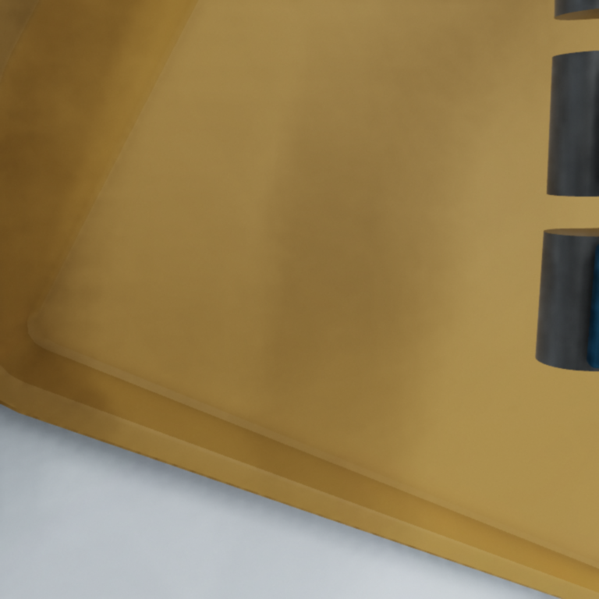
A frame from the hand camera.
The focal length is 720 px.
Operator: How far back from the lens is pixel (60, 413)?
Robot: 192mm
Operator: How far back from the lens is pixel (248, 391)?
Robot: 232mm
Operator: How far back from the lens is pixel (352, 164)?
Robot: 236mm
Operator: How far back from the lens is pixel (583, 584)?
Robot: 316mm
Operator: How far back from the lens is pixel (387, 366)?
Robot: 257mm
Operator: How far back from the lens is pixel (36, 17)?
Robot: 159mm
